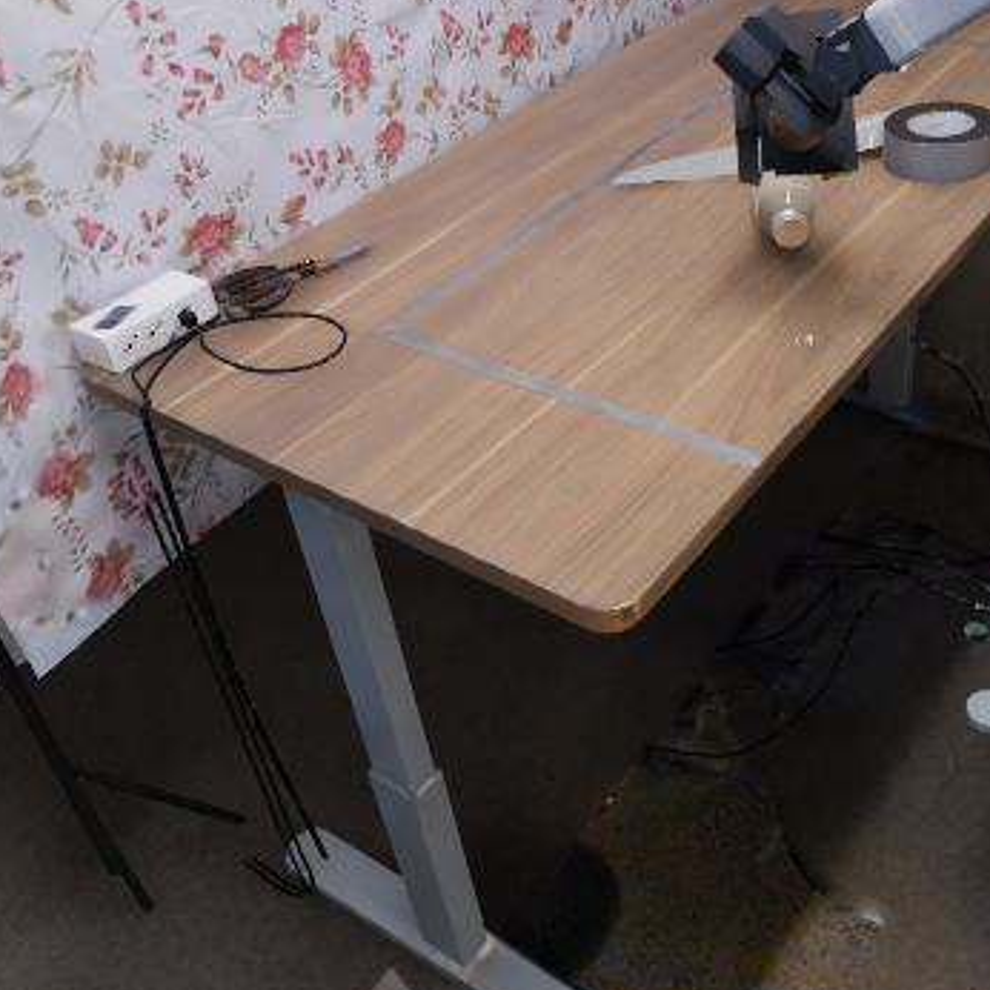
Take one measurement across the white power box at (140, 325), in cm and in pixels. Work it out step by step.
Physical size ≈ 15.8 cm
Opposite edges: (80, 358), (211, 286)
Size in the image = √((211 - 80)² + (358 - 286)²) = 149 px
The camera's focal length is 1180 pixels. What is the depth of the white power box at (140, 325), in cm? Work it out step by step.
Depth = focal length · physical size / size in the image = 1180 · 15.8 / 149 = 125.1 cm
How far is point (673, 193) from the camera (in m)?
1.474
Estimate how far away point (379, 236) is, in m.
1.466
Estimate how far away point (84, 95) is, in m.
1.205
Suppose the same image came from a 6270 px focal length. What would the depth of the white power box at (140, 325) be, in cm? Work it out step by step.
Depth = focal length · physical size / size in the image = 6270 · 15.8 / 149 = 664.9 cm
